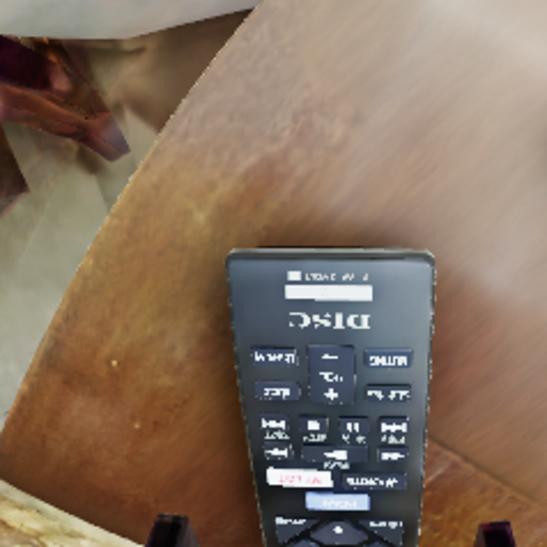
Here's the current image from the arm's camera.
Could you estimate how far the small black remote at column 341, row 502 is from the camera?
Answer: That's 123 mm.
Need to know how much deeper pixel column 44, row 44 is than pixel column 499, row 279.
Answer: Around 448 mm deeper.
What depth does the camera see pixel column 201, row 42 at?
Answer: Somewhere near 658 mm.
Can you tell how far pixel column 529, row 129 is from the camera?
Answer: 105 mm from the camera.
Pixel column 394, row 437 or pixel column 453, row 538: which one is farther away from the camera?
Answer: Farther: pixel column 453, row 538
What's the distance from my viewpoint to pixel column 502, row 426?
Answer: Looks like 131 mm.
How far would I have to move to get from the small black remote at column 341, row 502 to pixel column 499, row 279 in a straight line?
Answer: My estimate is 71 mm.
